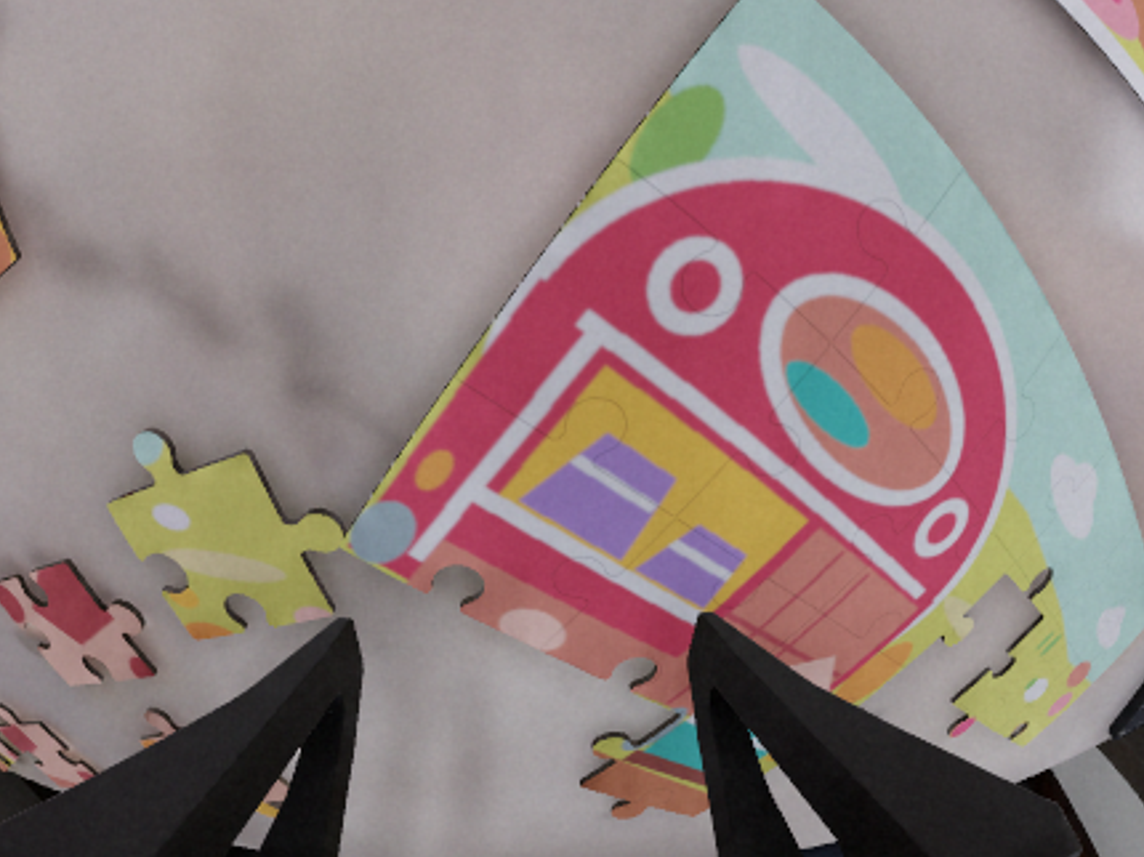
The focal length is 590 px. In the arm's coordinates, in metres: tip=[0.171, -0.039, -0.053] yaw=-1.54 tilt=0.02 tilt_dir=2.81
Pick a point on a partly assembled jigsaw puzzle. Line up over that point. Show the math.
Partly assembled jigsaw puzzle: at (775, 384)
Where the gripper would land: (524, 576)
Offset right in the picture ≈ 0.048 m
Offset up in the picture ≈ 0.045 m
Picture right, in the arm's axes = (cos(yaw), sin(yaw)) = (cos(-1.54), sin(-1.54)) = (0.031, -1.000)
Picture up, in the arm's axes = (-sin(yaw), cos(yaw)) = (1.000, 0.031)
Move = offset right × picture right + offset up × picture up = 0.048 × (0.031, -1.000) + 0.045 × (1.000, 0.031) = (0.046, -0.047) m
Goal = tip + move = (0.171, -0.039) + (0.046, -0.047) = (0.217, -0.086) m
Distance to move = √(0.046² + (-0.047)²) = 0.066 m
Lined up to begin with (within 0.02 m)? 0.066 ≥ 0.02, so no
